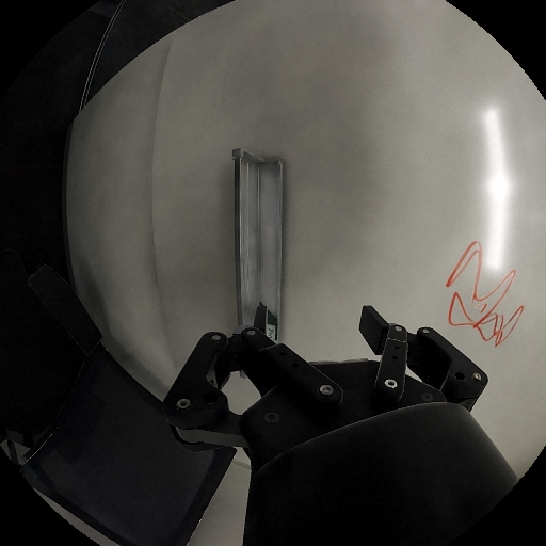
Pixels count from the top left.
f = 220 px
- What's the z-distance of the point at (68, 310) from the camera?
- Approximately 384 millimeters.
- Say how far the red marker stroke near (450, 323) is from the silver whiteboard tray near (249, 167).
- Approximately 343 millimeters.
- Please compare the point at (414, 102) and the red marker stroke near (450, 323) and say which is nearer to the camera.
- The point at (414, 102).
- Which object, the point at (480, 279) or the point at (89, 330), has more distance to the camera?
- The point at (89, 330).
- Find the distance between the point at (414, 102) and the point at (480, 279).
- Approximately 246 millimeters.
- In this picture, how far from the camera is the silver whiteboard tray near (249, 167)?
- Approximately 260 millimeters.
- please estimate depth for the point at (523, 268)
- Approximately 167 millimeters.
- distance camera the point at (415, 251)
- Approximately 236 millimeters.
